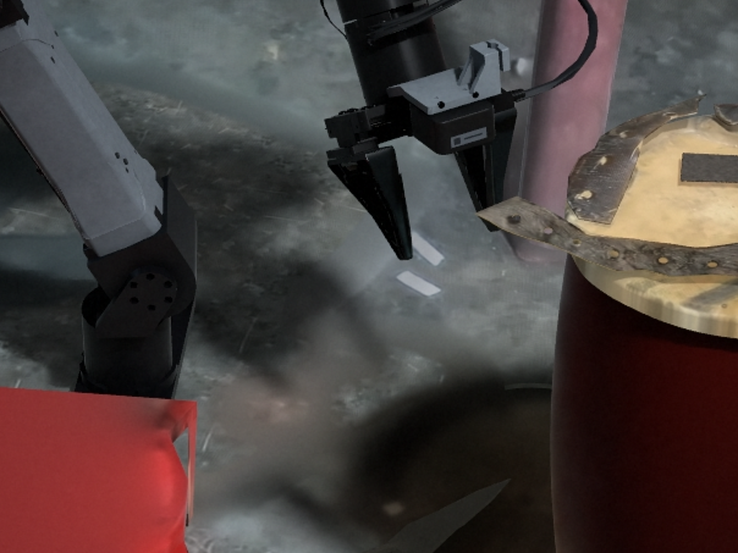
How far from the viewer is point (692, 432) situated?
1.64m

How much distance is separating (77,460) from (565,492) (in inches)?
12.38

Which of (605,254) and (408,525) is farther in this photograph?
(408,525)

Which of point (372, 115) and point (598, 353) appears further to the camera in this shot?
point (372, 115)

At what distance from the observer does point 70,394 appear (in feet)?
6.12

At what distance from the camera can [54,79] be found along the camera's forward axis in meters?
1.85

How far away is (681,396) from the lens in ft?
5.33

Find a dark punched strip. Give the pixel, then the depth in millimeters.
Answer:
(530, 228), 1627 millimeters

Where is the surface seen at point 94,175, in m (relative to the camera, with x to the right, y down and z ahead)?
(-0.183, -0.068, 1.902)

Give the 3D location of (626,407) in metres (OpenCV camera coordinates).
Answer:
(0.149, 0.076, 1.651)

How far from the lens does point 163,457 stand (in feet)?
5.97

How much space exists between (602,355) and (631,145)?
0.13 meters

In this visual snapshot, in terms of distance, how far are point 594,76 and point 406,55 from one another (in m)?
0.29

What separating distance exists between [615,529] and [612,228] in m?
0.19

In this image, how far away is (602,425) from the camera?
167.3 centimetres

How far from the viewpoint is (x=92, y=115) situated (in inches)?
74.21

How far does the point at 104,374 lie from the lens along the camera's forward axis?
6.578ft
